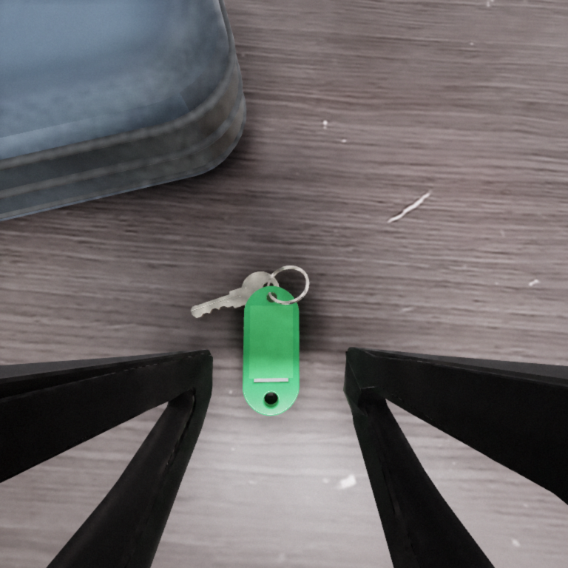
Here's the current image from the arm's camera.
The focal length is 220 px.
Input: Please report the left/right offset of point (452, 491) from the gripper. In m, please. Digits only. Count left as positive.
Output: -0.067
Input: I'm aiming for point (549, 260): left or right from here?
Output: right
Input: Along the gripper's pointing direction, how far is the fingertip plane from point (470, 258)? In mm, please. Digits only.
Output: 29
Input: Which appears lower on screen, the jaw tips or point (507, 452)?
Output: point (507, 452)
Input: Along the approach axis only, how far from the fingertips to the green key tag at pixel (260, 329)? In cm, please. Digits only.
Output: 1.6
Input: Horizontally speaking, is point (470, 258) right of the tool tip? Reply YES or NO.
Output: YES
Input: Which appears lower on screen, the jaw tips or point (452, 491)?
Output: point (452, 491)
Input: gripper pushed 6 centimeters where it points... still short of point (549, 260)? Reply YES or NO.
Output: NO
